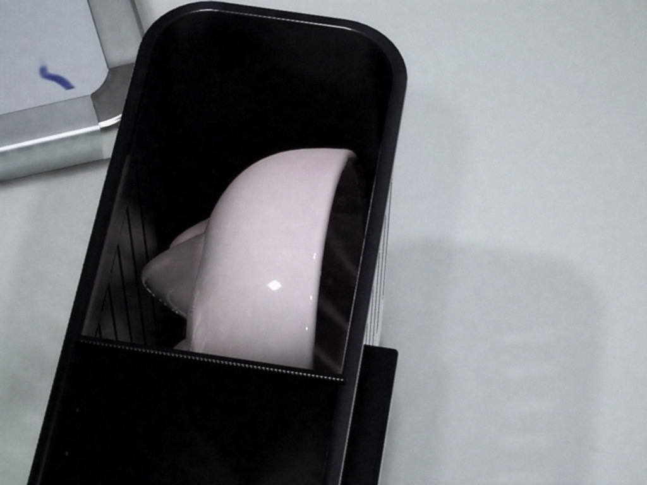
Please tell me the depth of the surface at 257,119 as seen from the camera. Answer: about 549 mm
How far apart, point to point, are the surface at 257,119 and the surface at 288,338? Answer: about 75 mm
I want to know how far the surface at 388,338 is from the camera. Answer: about 600 mm
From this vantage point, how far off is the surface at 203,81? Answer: about 538 mm
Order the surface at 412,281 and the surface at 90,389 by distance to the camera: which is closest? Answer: the surface at 90,389
